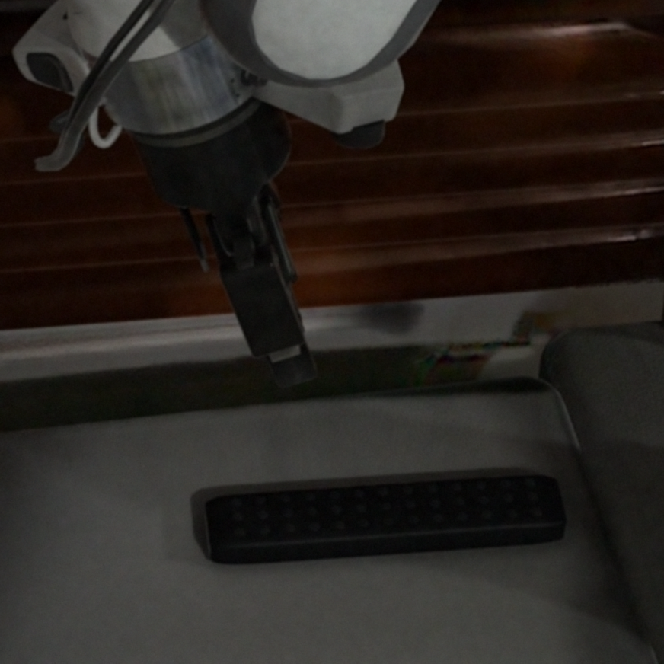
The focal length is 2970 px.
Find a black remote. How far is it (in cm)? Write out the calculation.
Pixel: (462, 507)
Edges: (206, 531), (564, 507)
Size in the image = sqrt((564 - 206)^2 + (531 - 507)^2) = 359 px
True size ≈ 20.3 cm
Depth = focal length * true size / size in the image = 2970 * 20.3 / 359 = 167.9 cm
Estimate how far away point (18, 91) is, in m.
1.637
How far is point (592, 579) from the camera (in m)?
1.666
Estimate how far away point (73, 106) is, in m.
1.299
